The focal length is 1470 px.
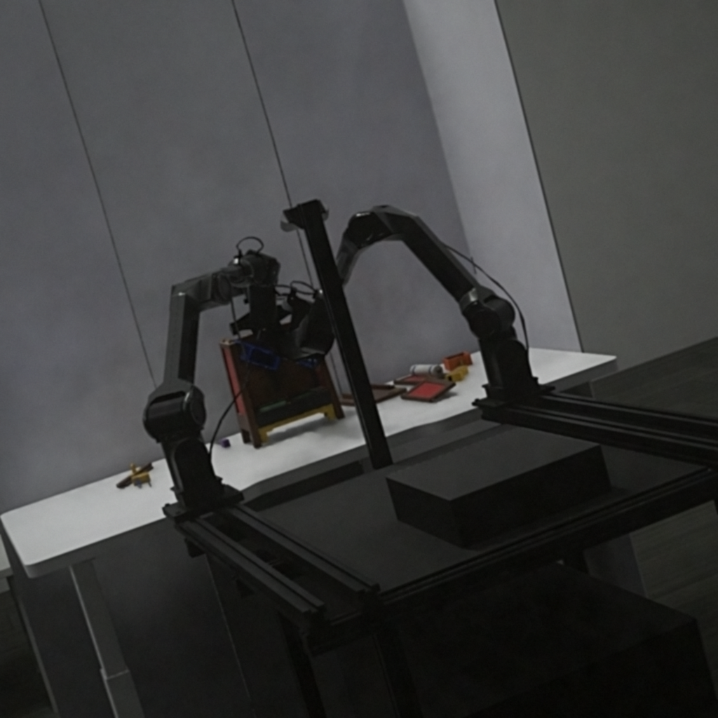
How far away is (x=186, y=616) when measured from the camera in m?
3.25

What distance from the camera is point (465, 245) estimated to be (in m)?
3.42

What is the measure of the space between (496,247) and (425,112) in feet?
1.18

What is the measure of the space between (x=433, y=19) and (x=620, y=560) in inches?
49.69

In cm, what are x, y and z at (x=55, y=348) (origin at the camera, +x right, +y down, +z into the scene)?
(-64.9, -2.3, 313.0)

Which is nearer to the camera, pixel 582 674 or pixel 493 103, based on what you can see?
pixel 582 674

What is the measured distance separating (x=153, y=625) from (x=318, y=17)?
140.0 centimetres

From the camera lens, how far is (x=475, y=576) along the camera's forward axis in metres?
1.85

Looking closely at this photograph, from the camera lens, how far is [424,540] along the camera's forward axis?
6.633ft

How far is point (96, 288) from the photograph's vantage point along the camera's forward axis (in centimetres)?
315.1

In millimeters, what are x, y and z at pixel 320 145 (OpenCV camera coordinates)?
(-87, -480, 3294)

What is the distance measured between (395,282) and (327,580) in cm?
150.5

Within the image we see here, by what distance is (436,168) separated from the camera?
3.39m

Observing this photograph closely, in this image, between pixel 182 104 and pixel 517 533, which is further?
pixel 182 104

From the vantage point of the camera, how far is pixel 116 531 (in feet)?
8.57

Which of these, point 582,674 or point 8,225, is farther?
point 8,225

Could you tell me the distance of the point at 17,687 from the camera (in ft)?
14.67
